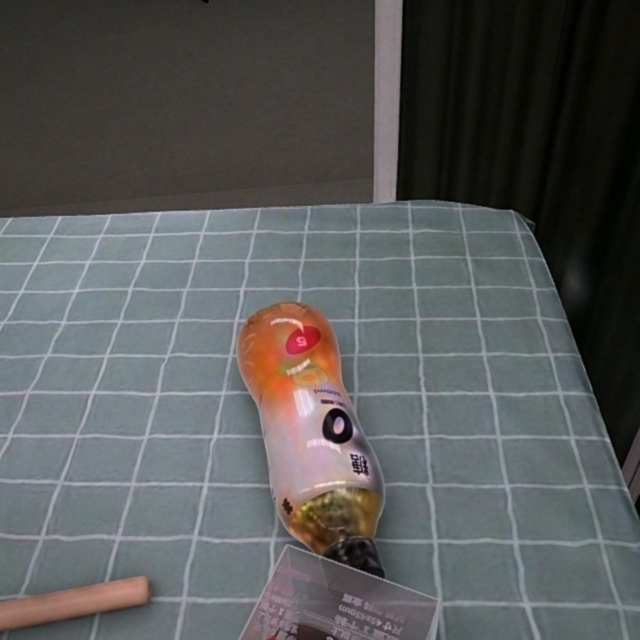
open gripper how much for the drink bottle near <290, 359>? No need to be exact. Close to 6 centimeters.
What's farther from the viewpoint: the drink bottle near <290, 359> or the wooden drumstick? Looks like the drink bottle.
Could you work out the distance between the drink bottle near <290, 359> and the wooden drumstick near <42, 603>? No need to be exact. I'd say 20 centimeters.
